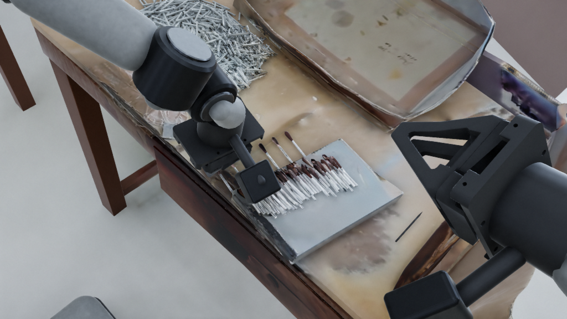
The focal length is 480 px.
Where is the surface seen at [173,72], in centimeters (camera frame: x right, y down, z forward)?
(-9.8, -7.8, 42.8)

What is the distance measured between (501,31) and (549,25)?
0.712 feet

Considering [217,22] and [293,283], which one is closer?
[293,283]

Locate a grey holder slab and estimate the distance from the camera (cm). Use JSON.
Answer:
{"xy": [370, 198], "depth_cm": 69.6}

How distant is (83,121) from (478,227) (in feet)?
2.954

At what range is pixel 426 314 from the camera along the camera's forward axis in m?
0.276

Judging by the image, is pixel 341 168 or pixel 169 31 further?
pixel 341 168

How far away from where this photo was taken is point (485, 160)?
0.986 ft

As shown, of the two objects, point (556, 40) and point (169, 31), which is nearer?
point (169, 31)

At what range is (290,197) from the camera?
67.5 centimetres

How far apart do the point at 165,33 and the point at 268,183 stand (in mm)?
218

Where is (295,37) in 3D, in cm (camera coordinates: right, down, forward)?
(2.2, -21.7, 85.4)

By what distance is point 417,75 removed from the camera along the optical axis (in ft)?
2.721

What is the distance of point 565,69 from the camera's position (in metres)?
1.857

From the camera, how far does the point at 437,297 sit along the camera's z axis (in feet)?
0.906

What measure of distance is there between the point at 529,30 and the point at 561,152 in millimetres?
1439

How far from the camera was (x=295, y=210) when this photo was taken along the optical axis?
2.199 feet

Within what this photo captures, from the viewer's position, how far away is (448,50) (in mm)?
849
